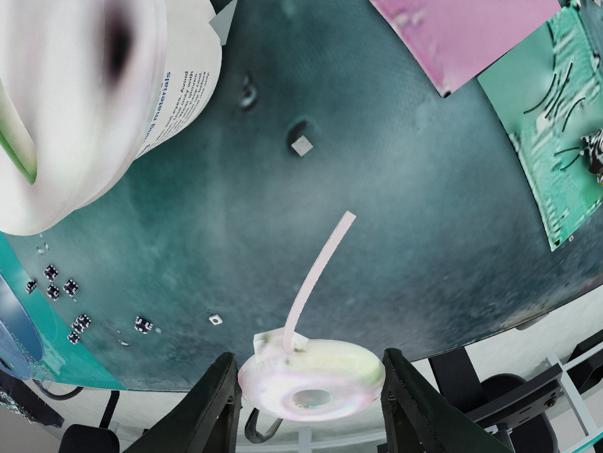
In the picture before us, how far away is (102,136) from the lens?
0.118 ft

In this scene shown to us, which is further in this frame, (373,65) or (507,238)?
(507,238)

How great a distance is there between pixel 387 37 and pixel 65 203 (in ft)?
0.338

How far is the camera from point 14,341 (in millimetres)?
142

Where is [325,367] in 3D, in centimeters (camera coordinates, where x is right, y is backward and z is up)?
(0.7, -7.8, -4.0)

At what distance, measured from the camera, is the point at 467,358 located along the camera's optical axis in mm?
291

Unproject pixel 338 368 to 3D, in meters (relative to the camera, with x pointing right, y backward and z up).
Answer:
(0.011, -0.079, -0.041)

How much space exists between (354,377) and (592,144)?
144mm

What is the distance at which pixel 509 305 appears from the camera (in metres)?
0.146

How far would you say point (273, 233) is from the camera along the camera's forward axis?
122 millimetres

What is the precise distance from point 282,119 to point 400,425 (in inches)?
4.29

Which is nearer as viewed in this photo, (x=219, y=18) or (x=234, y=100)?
(x=219, y=18)

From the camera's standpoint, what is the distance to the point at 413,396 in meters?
0.063

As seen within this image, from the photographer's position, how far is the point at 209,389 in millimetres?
69

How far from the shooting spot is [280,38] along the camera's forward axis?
0.086 metres

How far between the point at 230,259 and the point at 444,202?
0.095 metres
